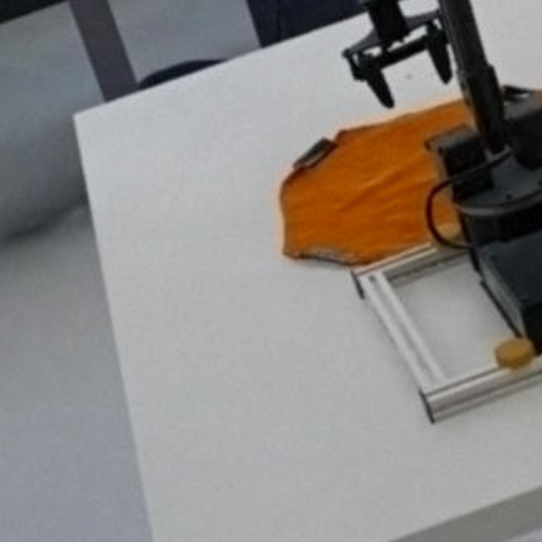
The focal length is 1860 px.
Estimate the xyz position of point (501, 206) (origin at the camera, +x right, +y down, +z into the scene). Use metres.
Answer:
(0.178, -0.049, 1.436)

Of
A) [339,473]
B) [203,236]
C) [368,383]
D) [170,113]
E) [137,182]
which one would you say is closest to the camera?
[339,473]

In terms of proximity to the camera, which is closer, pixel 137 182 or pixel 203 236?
pixel 203 236

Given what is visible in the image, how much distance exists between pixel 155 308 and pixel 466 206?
34.1 cm

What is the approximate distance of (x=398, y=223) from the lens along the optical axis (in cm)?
165.5

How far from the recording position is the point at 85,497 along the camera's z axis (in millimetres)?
2820

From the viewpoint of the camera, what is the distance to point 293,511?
1.32m

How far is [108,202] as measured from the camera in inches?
74.62

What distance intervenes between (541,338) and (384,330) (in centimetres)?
16.6

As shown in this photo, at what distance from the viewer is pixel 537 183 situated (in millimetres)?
1439

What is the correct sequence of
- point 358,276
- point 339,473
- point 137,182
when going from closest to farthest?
point 339,473
point 358,276
point 137,182

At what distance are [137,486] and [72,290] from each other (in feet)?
2.41

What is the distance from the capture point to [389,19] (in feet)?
5.48

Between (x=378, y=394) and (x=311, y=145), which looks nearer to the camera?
(x=378, y=394)

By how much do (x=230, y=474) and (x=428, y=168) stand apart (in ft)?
1.52

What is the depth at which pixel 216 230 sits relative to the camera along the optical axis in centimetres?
176.2

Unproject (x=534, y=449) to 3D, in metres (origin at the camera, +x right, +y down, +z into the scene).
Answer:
(0.184, 0.125, 1.301)

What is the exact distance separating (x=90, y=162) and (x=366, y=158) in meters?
0.35

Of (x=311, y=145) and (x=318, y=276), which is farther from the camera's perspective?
(x=311, y=145)

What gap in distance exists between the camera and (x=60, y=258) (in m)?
3.60

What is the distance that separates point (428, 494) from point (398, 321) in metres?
0.22

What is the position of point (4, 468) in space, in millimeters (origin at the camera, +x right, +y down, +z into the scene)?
(-424, 313, 2969)

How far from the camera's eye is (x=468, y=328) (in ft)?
4.82
